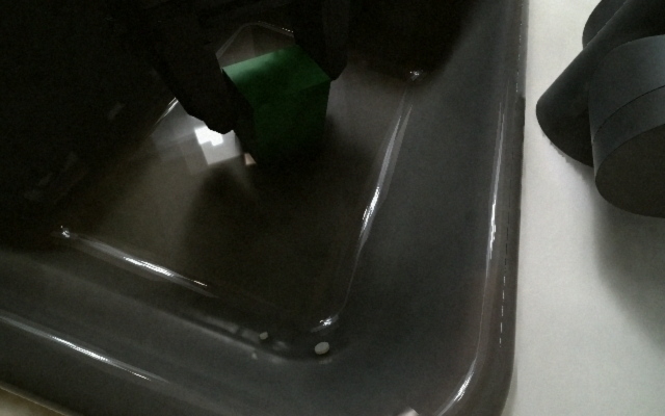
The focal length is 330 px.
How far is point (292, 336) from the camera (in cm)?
12.0
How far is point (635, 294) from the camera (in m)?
0.083
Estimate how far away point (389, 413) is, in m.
0.063
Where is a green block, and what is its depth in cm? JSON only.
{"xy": [263, 106], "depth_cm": 12.9}
